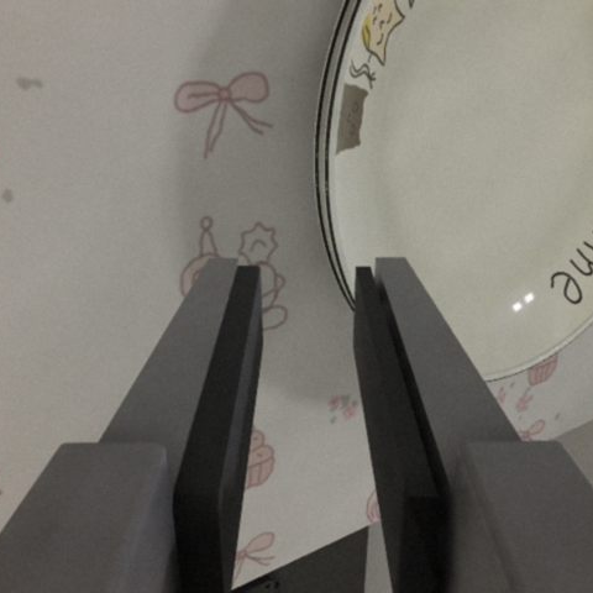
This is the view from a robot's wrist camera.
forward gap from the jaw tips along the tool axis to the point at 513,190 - 0.184 m
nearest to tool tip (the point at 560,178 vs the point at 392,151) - The point at 392,151
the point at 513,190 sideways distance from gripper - 0.091 m right
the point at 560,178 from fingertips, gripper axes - 0.117 m right, 0.026 m down, 0.199 m forward
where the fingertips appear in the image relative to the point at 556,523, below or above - Above
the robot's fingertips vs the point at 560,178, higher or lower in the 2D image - Lower
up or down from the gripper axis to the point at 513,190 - Down
